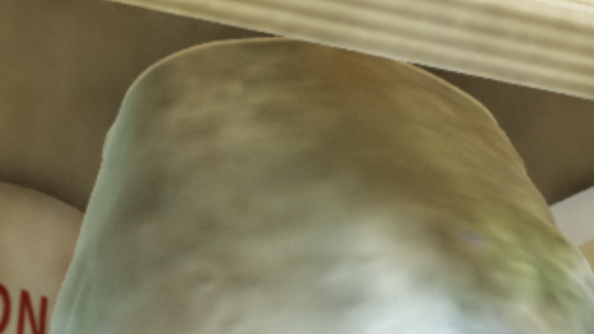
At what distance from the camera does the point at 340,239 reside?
0.14 m

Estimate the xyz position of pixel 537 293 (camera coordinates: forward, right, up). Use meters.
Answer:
(0.135, 0.024, -0.013)

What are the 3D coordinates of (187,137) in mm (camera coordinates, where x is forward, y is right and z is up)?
(157, -13, 4)

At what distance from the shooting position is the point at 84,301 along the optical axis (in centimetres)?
14.3

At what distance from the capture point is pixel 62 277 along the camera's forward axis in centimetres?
21.0

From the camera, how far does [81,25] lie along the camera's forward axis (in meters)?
0.20

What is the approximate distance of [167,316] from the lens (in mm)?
134

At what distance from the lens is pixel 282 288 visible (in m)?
0.13

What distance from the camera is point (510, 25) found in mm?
104

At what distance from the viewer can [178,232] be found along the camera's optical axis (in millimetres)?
143

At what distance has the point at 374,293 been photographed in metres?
0.13
